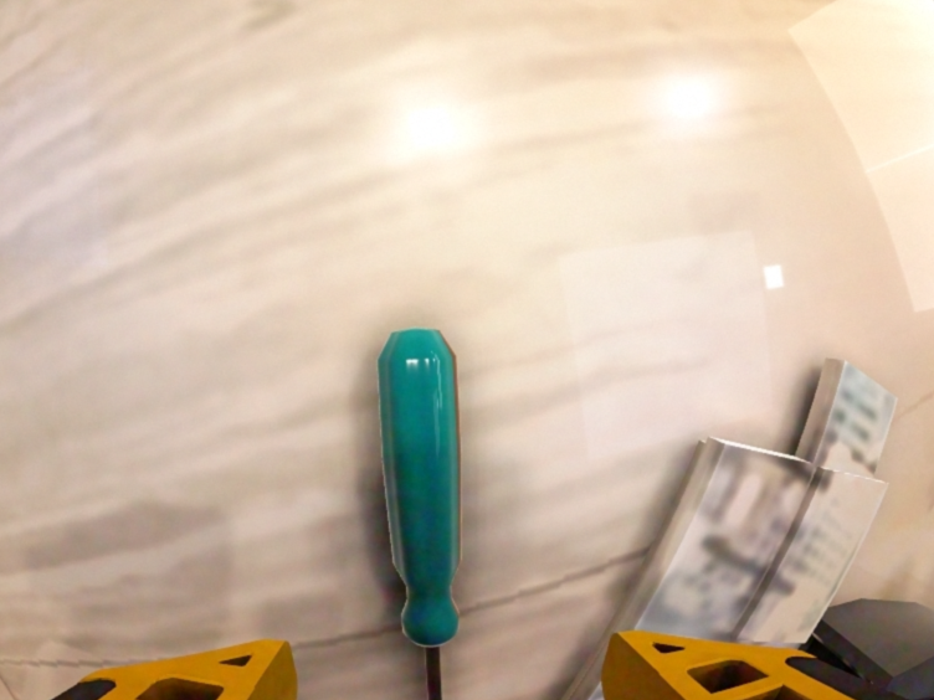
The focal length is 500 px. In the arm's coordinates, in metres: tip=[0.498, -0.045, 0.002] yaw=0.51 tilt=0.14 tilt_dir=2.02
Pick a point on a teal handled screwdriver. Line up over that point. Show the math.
Teal handled screwdriver: at (432, 542)
Going straight down, the gripper lands at: (441, 550)
Error right in the picture ≈ -0.002 m
Error up in the picture ≈ 0.002 m
Picture right, in the arm's axes = (cos(yaw), sin(yaw)) = (cos(0.51), sin(0.51)) = (0.873, 0.488)
Picture up, in the arm's axes = (-sin(yaw), cos(yaw)) = (-0.488, 0.873)
Move = error right × picture right + error up × picture up = -0.002 × (0.873, 0.488) + 0.002 × (-0.488, 0.873) = (-0.003, 0.001) m
New position = tip + move = (0.498, -0.045) + (-0.003, 0.001) = (0.495, -0.044) m
Distance to move = √((-0.003)² + 0.001²) = 0.003 m
Lined up already (within 0.02 m)? 0.003 < 0.02, so yes
